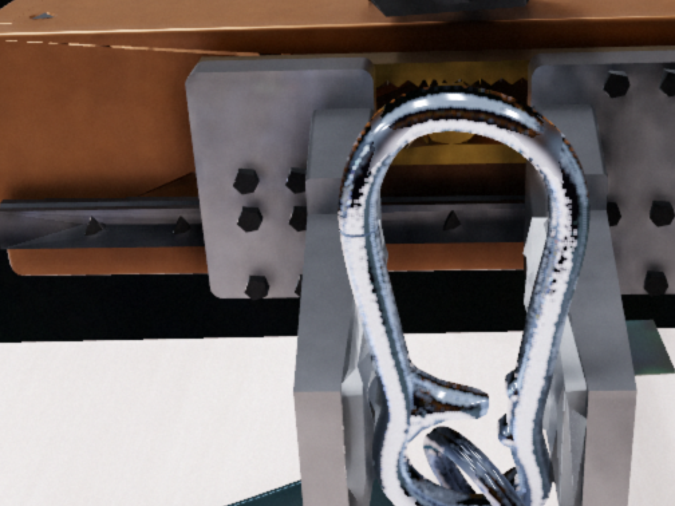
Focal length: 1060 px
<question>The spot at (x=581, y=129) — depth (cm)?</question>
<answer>14.3 centimeters</answer>
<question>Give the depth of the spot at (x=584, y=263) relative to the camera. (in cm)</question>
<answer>11.9 centimeters</answer>
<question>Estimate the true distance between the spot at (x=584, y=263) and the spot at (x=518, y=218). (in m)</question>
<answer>0.054 meters</answer>
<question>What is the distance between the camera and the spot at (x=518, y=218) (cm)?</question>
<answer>17.3 centimeters</answer>
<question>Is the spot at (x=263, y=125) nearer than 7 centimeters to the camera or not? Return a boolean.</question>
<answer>false</answer>
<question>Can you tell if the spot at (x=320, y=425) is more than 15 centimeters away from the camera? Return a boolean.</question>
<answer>false</answer>
